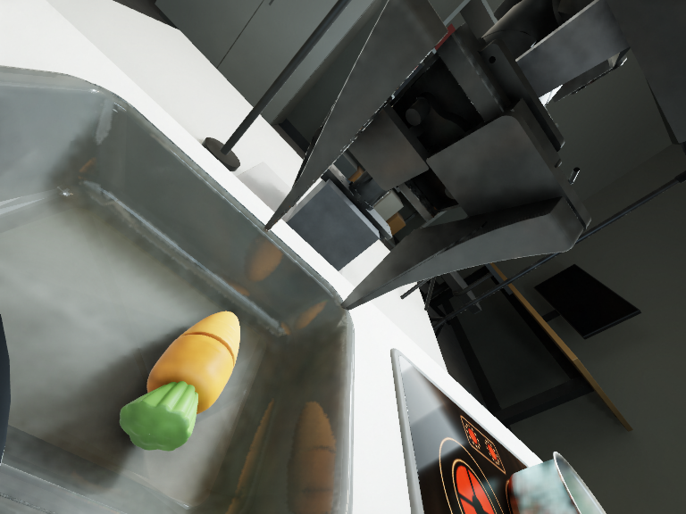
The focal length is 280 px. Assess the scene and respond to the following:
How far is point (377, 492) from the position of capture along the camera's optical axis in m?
0.145

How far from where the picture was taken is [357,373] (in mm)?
198

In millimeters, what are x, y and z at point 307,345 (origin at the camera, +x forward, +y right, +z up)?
(224, -28, -72)

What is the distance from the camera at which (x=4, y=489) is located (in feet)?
0.198

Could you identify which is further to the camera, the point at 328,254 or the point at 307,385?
the point at 328,254

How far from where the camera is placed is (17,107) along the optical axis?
5.19 inches

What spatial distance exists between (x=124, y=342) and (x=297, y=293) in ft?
0.382

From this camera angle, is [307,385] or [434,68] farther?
[307,385]

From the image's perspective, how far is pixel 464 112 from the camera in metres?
0.135

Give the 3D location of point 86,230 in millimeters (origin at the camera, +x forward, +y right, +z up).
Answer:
(176, -163, 17)

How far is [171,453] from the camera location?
0.140 meters

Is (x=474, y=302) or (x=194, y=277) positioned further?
(x=474, y=302)

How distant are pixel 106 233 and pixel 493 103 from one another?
23.4 centimetres

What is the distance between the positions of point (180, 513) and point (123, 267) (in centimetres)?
14.0

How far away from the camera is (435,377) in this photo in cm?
30.2

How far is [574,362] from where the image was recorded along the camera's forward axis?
1365 mm

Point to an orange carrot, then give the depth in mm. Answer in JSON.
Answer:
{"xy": [214, 324], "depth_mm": 167}

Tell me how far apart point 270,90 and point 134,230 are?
1.176ft
